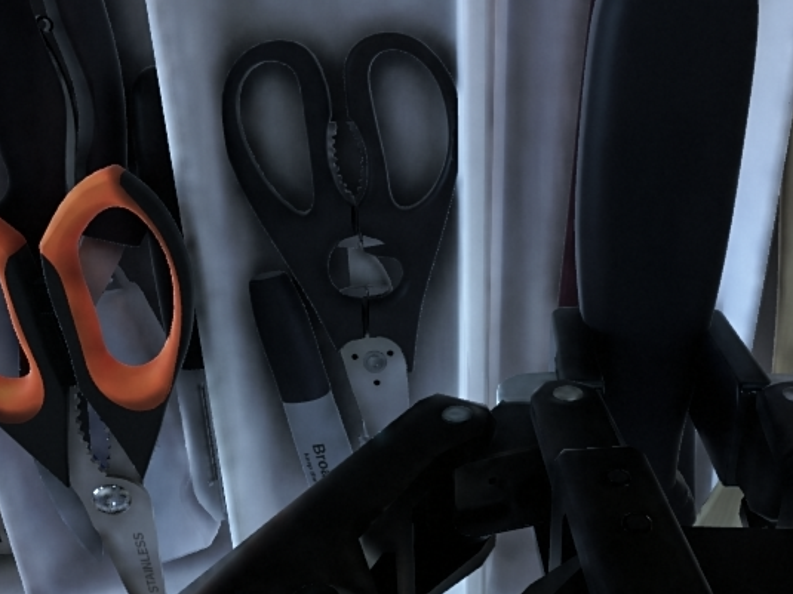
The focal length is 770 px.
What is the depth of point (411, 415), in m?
0.121
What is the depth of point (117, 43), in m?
0.270
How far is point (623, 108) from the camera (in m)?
0.134
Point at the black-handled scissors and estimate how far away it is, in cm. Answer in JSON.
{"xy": [383, 385], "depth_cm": 30.6}
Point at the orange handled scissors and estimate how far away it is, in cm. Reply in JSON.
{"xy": [125, 502], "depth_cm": 28.7}
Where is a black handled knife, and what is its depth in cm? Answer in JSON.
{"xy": [698, 82], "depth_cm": 13.2}
